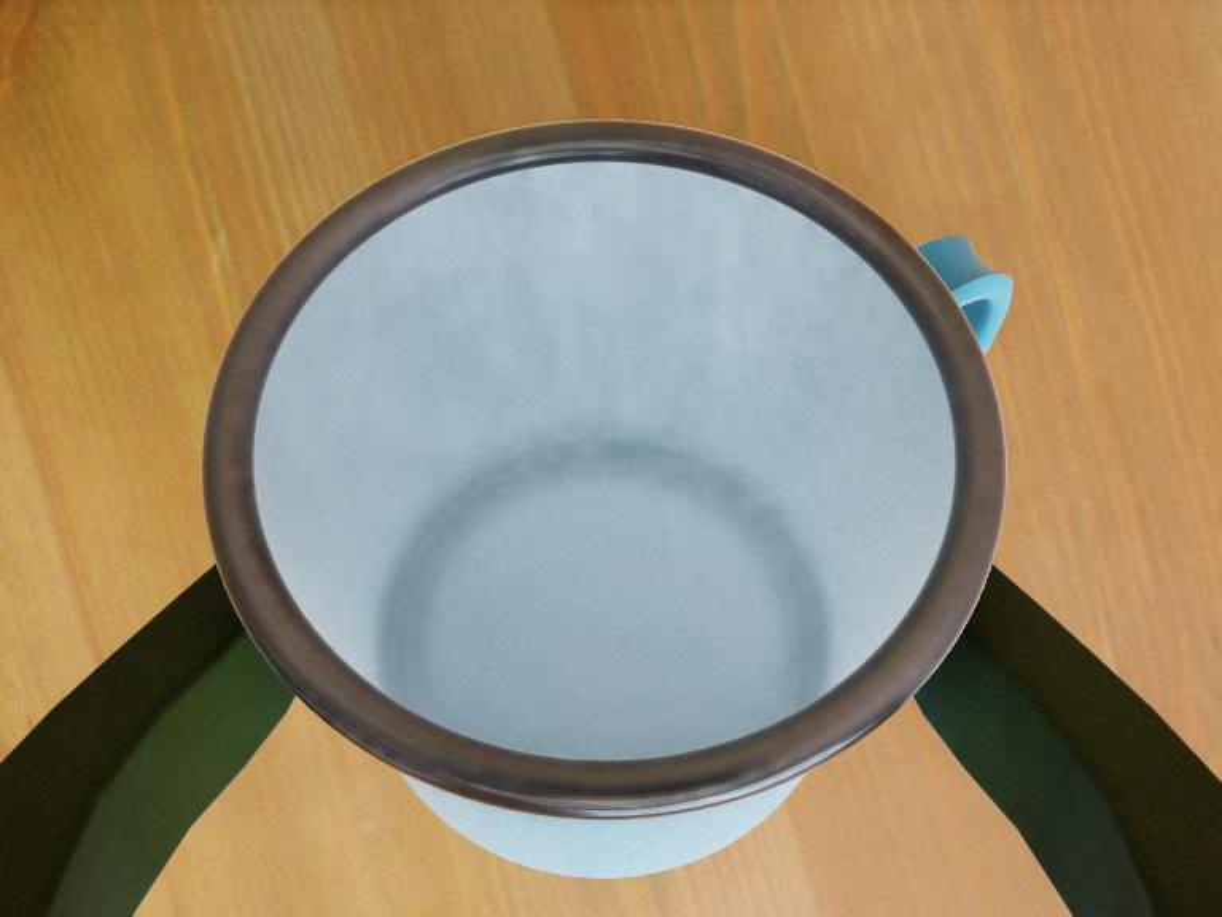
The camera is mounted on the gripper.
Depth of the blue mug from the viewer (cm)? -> 18.7 cm
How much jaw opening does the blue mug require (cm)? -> 8.6 cm
